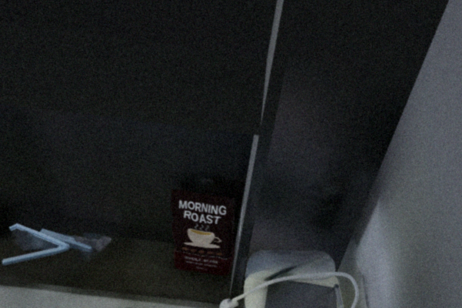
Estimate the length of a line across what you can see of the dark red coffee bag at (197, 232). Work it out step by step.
Actual size ≈ 12.9 cm
Opposite edges: (172, 232), (233, 232)
Size in pixels = 233 − 172 = 61 px
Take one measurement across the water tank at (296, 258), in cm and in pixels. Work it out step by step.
Actual size ≈ 16.4 cm
Opposite edges: (246, 265), (327, 254)
Size in pixels = √((327 − 246)² + (265 − 254)²) = 82 px
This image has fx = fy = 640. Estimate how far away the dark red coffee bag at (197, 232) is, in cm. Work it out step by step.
Distance = focal length × actual size / size in pixels = 640 × 12.9 / 61 = 135.3 cm
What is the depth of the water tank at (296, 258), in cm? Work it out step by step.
Distance = focal length × actual size / size in pixels = 640 × 16.4 / 82 = 128.0 cm
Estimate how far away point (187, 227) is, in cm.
132.4
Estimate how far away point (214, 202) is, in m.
1.287
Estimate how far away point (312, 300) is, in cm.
118.1
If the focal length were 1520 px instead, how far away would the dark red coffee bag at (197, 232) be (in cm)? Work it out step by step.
Distance = focal length × actual size / size in pixels = 1520 × 12.9 / 61 = 321.4 cm
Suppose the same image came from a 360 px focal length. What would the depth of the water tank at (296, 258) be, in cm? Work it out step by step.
Distance = focal length × actual size / size in pixels = 360 × 16.4 / 82 = 72.0 cm
